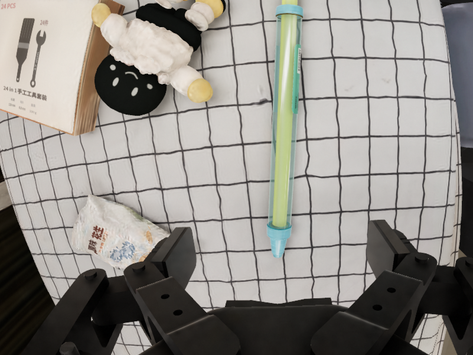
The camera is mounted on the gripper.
In the wrist camera image, what side-to-side and up-down translation aligns the tool tip with pixel (151, 66)?
[1] 12.8 cm right, 10.5 cm up [2] 12.8 cm right, 10.5 cm down [3] 12.8 cm left, 10.5 cm down [4] 12.8 cm left, 10.5 cm up
Answer:
4
What's the distance from the claw tips to pixel (87, 225)?
[1] 111.3 cm [2] 62.3 cm [3] 19.5 cm [4] 34.9 cm
Answer:
4
In the approach direction, what's the distance between the fingertips and pixel (151, 66)?
[1] 31.5 cm [2] 15.9 cm
Answer:
2
